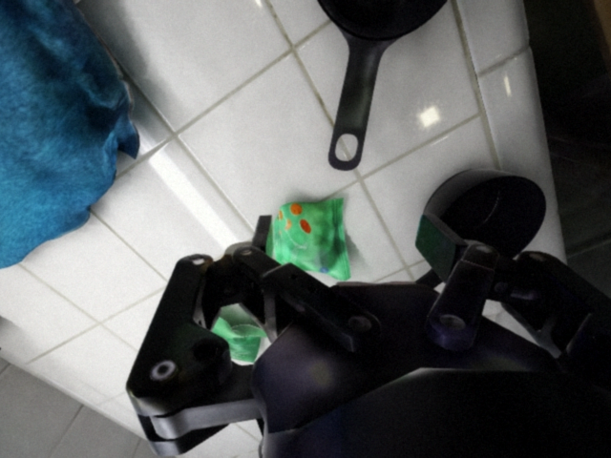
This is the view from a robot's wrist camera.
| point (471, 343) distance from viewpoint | 74 mm |
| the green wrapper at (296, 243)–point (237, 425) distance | 361 mm |
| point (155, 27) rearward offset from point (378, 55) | 28 mm |
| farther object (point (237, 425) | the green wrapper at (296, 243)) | Point (237, 425) |
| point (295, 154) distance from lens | 229 mm |
